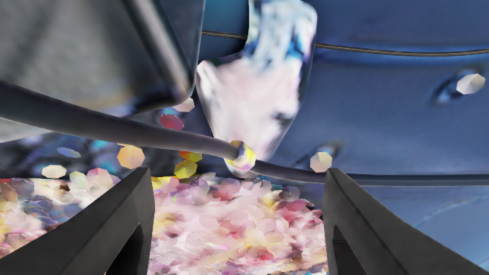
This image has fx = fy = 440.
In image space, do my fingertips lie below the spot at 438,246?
No

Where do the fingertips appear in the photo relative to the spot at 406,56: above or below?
Below

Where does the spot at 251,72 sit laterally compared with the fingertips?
Right by 0.4 cm

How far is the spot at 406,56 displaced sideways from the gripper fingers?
Right by 5.0 cm

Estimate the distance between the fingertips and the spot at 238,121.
About 2.4 cm

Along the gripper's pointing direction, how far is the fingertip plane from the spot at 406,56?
About 3.4 cm

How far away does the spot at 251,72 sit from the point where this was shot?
About 12.1 cm

